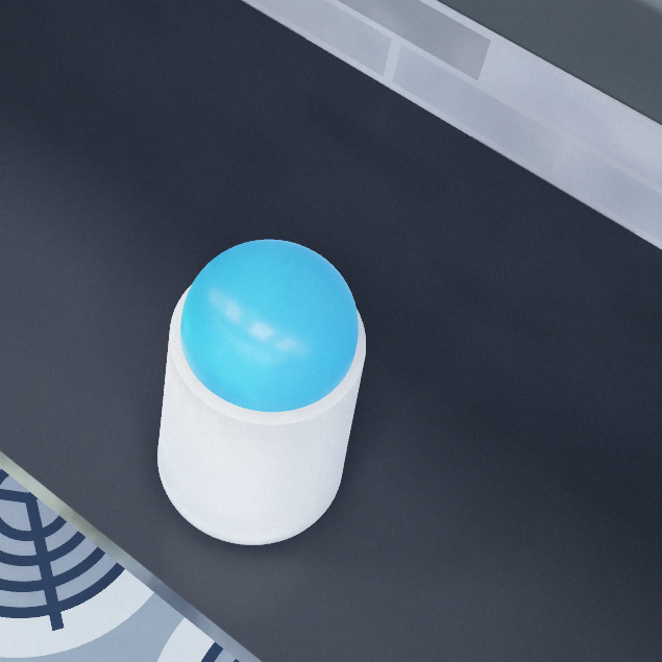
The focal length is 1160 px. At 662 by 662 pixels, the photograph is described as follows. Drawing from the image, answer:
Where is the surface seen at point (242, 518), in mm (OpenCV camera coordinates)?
(-15, 32, 200)

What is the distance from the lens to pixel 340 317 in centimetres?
17.1

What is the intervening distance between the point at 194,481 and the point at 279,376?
0.04m

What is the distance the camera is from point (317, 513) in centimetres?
20.9

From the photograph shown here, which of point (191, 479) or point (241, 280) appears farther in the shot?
point (191, 479)

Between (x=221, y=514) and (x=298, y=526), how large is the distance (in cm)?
1.6

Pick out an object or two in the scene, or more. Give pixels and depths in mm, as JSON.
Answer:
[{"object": "white bottle", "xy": [296, 396], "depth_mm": 171}]

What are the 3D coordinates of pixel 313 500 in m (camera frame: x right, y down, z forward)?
(-0.003, 0.029, 0.202)

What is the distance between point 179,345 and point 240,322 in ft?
0.05

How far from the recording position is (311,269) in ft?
0.56

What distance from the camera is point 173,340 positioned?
0.585ft

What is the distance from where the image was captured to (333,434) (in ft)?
0.61

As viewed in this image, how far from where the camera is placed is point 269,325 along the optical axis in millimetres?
166

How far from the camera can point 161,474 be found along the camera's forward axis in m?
0.21

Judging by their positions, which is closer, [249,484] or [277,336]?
[277,336]

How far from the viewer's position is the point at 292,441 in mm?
179
